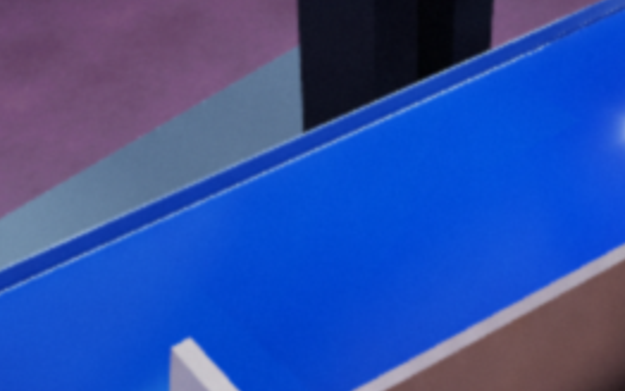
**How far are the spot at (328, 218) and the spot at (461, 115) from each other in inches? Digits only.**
2.4

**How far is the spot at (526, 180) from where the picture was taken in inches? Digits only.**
14.5

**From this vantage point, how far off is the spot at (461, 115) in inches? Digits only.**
15.5

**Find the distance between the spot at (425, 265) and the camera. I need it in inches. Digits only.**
13.5

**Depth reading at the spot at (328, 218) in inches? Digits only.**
14.1

